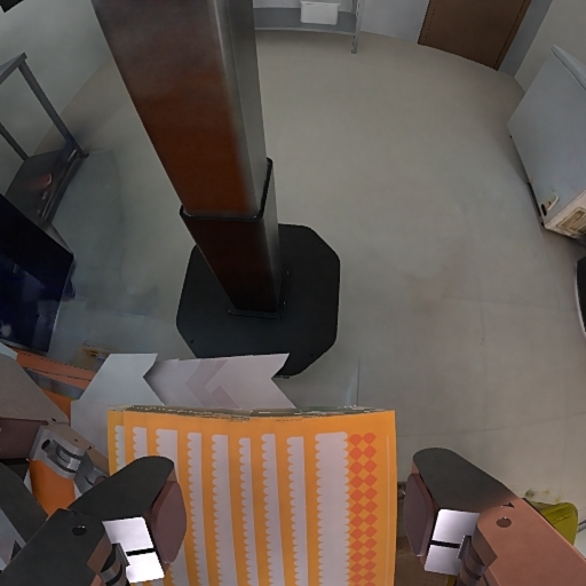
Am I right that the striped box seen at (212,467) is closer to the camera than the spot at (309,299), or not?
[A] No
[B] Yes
[B] Yes
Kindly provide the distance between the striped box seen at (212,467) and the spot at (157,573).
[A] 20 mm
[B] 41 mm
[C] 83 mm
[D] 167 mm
[C] 83 mm
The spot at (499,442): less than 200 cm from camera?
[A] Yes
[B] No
[A] Yes
